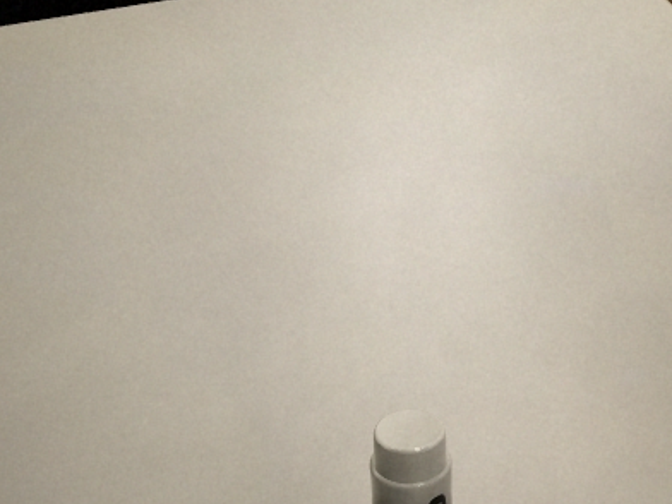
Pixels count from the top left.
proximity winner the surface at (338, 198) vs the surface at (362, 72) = the surface at (338, 198)
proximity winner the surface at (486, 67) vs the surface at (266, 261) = the surface at (266, 261)
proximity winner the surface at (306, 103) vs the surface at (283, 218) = the surface at (283, 218)
